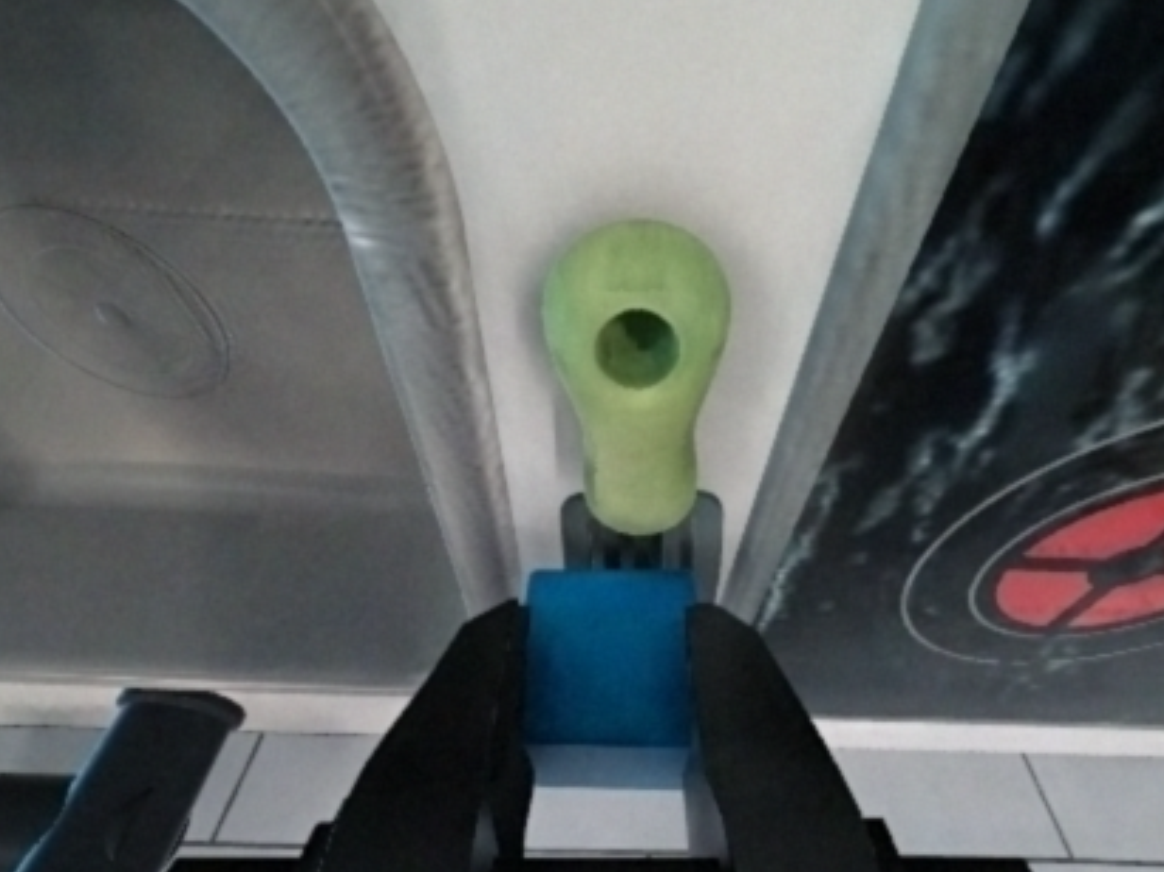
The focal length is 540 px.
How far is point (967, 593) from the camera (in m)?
0.12
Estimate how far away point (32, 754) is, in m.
0.20
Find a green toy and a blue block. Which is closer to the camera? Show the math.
Green toy: pixel (618, 352), depth ≈ 6.6 cm
Blue block: pixel (593, 646), depth ≈ 8.6 cm
Comparison: 6.6 < 8.6
Closer: green toy
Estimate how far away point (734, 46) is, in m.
0.06
